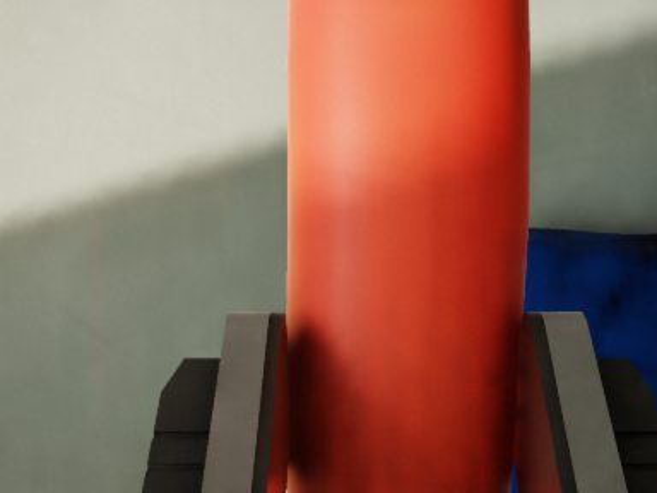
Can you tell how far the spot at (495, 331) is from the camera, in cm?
Estimated at 11 centimetres.
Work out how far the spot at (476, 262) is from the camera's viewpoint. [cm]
11 centimetres from the camera.
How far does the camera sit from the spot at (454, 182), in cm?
I'd estimate 11 centimetres.
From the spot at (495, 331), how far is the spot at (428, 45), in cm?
Somewhere around 3 centimetres.
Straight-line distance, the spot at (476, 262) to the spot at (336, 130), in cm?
It's about 2 centimetres.
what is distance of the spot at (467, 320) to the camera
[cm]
Maybe 11 centimetres.
